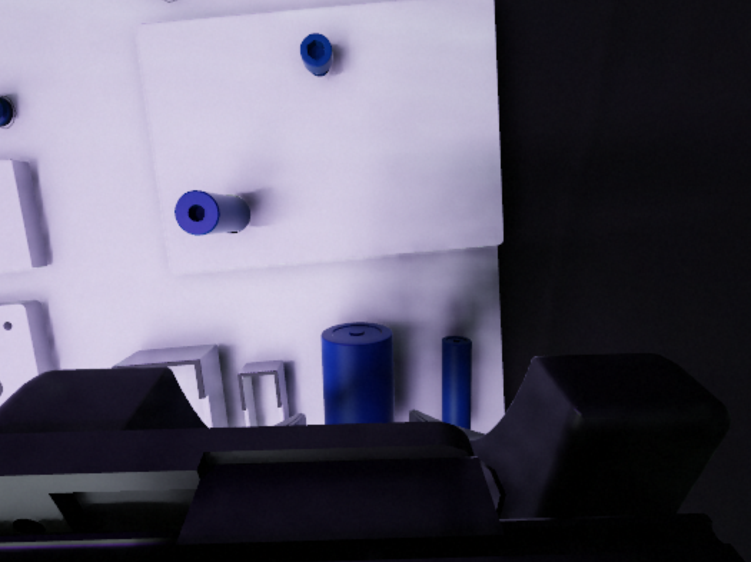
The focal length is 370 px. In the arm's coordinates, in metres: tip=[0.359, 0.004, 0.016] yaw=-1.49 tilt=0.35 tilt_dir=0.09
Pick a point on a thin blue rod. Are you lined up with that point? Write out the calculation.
Thin blue rod: pixel (451, 345)
Where the gripper would land: (357, 386)
Offset right in the picture ≈ 0.044 m
Offset up in the picture ≈ 0.025 m
Picture right, in the arm's axes = (cos(yaw), sin(yaw)) = (cos(-1.49), sin(-1.49)) = (0.081, -0.997)
Picture up, in the arm's axes = (-sin(yaw), cos(yaw)) = (0.997, 0.081)
Move = offset right * picture right + offset up * picture up = 0.044 * (0.081, -0.997) + 0.025 * (0.997, 0.081) = (0.028, -0.042) m
Target = tip + move = (0.359, 0.004) + (0.028, -0.042) = (0.387, -0.038) m
Length of the move = sqrt(0.028^2 + (-0.042)^2) = 0.050 m
Lined up (within 0.02 m)? 0.050 >= 0.02, so no
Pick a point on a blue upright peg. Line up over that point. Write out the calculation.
Blue upright peg: pixel (202, 209)
Where the gripper would land: (357, 386)
Offset right in the picture ≈ -0.054 m
Offset up in the picture ≈ 0.089 m
Picture right, in the arm's axes = (cos(yaw), sin(yaw)) = (cos(-1.49), sin(-1.49)) = (0.081, -0.997)
Picture up, in the arm's axes = (-sin(yaw), cos(yaw)) = (0.997, 0.081)
Move = offset right * picture right + offset up * picture up = -0.054 * (0.081, -0.997) + 0.089 * (0.997, 0.081) = (0.084, 0.061) m
Target = tip + move = (0.359, 0.004) + (0.084, 0.061) = (0.443, 0.065) m
Length of the move = sqrt(0.084^2 + 0.061^2) = 0.104 m
Lined up to begin with (within 0.02 m)? 0.104 >= 0.02, so no
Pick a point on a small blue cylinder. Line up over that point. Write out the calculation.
Small blue cylinder: pixel (316, 46)
Where the gripper would land: (357, 386)
Offset right in the picture ≈ -0.012 m
Offset up in the picture ≈ 0.152 m
Picture right, in the arm's axes = (cos(yaw), sin(yaw)) = (cos(-1.49), sin(-1.49)) = (0.081, -0.997)
Picture up, in the arm's axes = (-sin(yaw), cos(yaw)) = (0.997, 0.081)
Move = offset right * picture right + offset up * picture up = -0.012 * (0.081, -0.997) + 0.152 * (0.997, 0.081) = (0.151, 0.024) m
Target = tip + move = (0.359, 0.004) + (0.151, 0.024) = (0.510, 0.028) m
Length of the move = sqrt(0.151^2 + 0.024^2) = 0.153 m
Lined up to begin with (within 0.02 m)? 0.153 >= 0.02, so no
